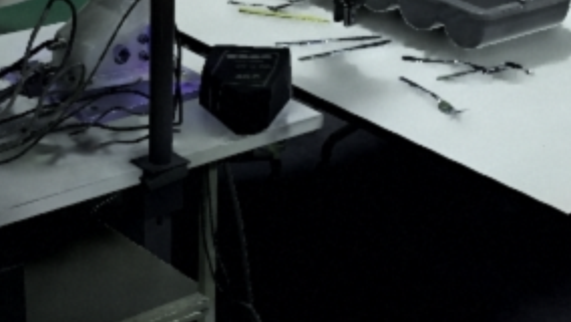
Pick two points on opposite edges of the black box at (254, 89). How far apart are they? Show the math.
Physical span ≈ 14.6 cm
Edges: (199, 89), (291, 89)
Span in the image = 291 - 199 = 92 px
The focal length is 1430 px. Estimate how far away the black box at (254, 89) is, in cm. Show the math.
Distance from the camera = focal length × physical span / span in the image = 1430 × 14.6 / 92 = 226.9 cm
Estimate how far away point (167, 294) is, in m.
2.335
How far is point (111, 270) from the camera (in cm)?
239.3
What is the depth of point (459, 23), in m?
2.667
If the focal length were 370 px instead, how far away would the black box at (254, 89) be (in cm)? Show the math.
Distance from the camera = focal length × physical span / span in the image = 370 × 14.6 / 92 = 58.7 cm
